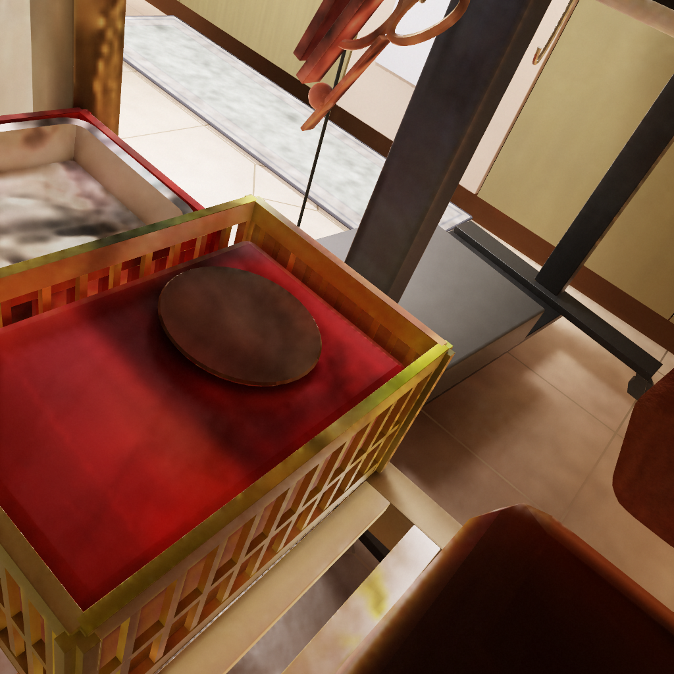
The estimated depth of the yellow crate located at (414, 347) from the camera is 518 millimetres.
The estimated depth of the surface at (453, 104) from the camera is 588 millimetres.
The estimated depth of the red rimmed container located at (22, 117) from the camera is 613 millimetres.
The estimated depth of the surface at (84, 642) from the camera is 270 millimetres.
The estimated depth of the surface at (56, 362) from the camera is 409 millimetres.
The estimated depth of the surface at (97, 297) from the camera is 466 millimetres.
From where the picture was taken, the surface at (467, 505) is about 1113 millimetres away.
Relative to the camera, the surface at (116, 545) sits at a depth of 334 millimetres.
